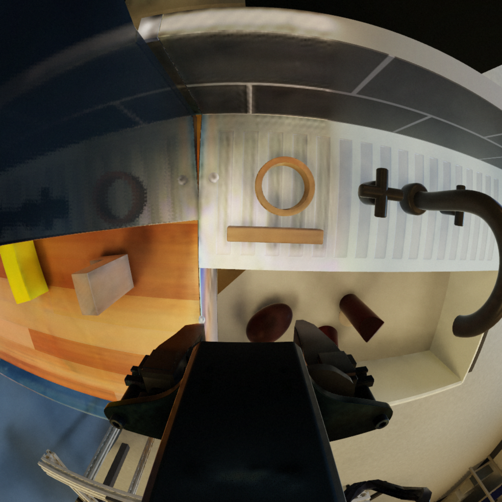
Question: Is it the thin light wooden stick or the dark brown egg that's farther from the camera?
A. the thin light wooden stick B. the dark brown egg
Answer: B

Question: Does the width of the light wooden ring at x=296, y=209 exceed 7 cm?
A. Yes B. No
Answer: B

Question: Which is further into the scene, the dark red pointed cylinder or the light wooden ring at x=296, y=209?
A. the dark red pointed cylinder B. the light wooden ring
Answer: A

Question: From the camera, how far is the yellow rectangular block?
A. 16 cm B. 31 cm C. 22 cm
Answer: A

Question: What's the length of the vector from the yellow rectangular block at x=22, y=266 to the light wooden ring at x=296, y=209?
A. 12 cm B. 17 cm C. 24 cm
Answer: C

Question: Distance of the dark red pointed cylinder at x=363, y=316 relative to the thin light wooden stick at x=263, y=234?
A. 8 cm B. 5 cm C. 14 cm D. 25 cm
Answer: C

